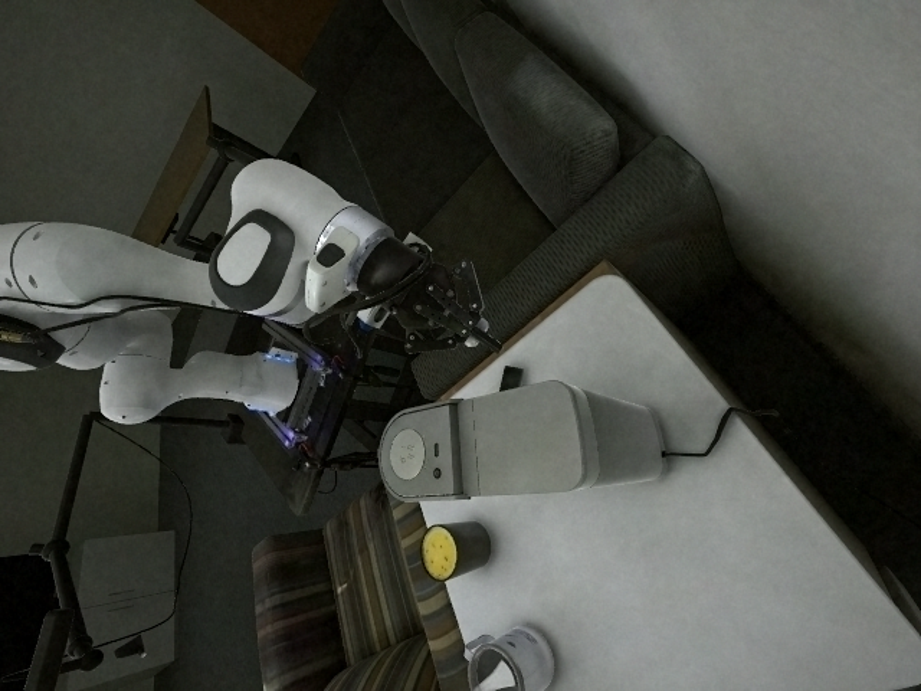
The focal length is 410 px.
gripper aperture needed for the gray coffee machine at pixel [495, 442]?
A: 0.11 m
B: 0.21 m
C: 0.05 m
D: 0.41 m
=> A
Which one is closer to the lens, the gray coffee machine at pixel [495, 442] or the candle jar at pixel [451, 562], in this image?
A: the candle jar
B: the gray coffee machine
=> B
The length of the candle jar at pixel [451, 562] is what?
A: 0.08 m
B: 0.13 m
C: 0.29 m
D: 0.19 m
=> B
